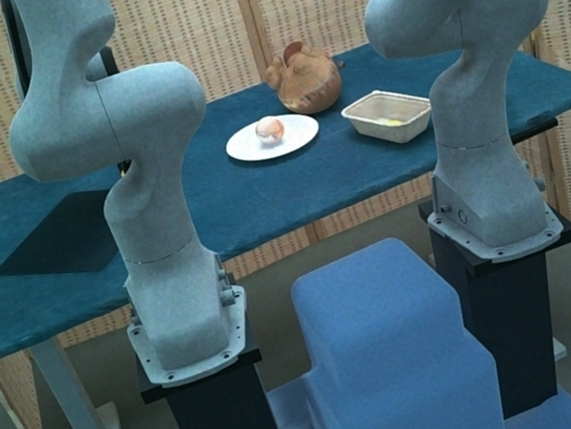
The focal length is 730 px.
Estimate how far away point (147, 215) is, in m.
0.981
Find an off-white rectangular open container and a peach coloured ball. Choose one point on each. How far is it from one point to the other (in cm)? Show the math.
Off-white rectangular open container: pixel (381, 106), depth ≈ 160.2 cm
Peach coloured ball: pixel (273, 126), depth ≈ 158.3 cm
Offset across the image ≈ 24.1 cm
Depth offset = 160.2 − 158.3 = 1.9 cm
Straight-line distance = √(offset across the image² + depth offset²) = √(24.1² + 1.9²) = 24.2 cm
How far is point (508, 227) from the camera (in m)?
1.066
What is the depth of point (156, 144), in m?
0.946
